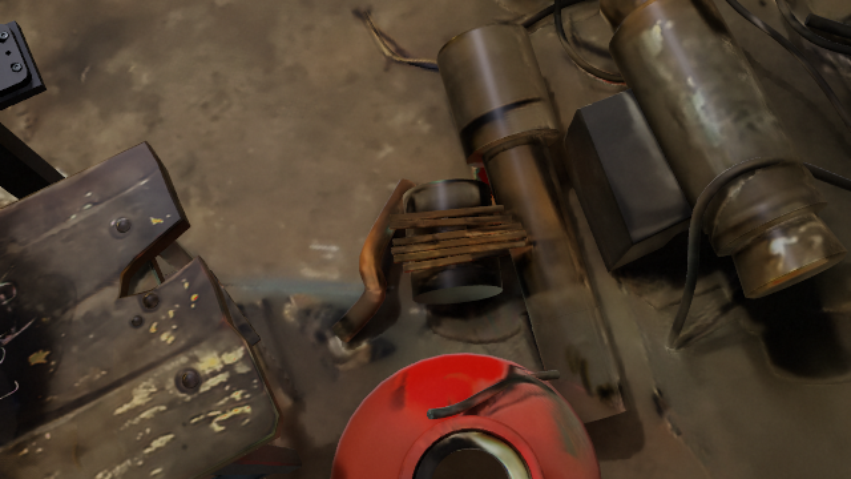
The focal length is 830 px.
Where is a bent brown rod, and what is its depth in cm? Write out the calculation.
Location: (370, 276)
Edges: (347, 341), (408, 179)
Size in pixels = sqrt((408 - 347)^2 + (341 - 179)^2) = 173 px
Physical size ≈ 27.0 cm
Depth = focal length * physical size / size in pixels = 830 * 27.0 / 173 = 129.5 cm
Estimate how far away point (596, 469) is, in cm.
100.2
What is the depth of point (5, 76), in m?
0.80
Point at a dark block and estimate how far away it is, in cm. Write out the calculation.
Location: (625, 190)
Edges: (588, 105), (654, 249)
Size in pixels = sqrt((654 - 588)^2 + (249 - 105)^2) = 158 px
Physical size ≈ 23.9 cm
Depth = focal length * physical size / size in pixels = 830 * 23.9 / 158 = 125.6 cm
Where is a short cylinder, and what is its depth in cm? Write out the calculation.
Location: (443, 280)
Edges: (412, 291), (501, 276)
Size in pixels = sqrt((501 - 412)^2 + (291 - 276)^2) = 90 px
Physical size ≈ 13.1 cm
Depth = focal length * physical size / size in pixels = 830 * 13.1 / 90 = 120.8 cm
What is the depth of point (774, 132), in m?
1.10
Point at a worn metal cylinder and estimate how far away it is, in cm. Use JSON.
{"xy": [696, 131], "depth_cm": 112.2}
